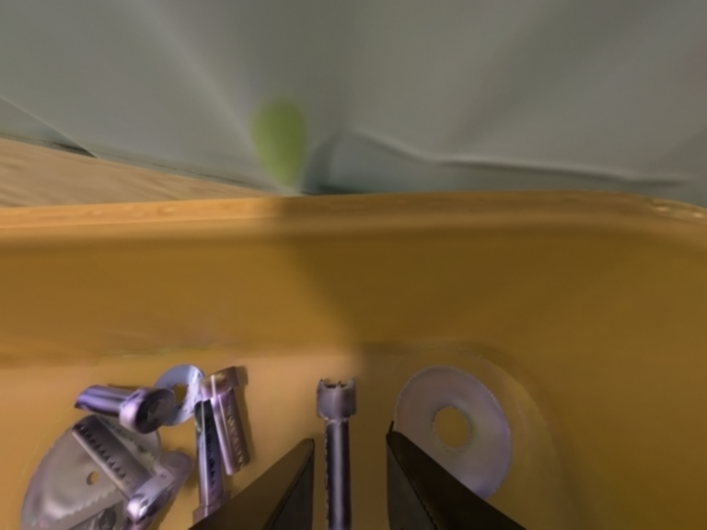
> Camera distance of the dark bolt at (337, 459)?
The depth is 5.9 cm.
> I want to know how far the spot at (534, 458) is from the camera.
6.5 cm from the camera.
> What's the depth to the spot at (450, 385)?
7.1 cm.
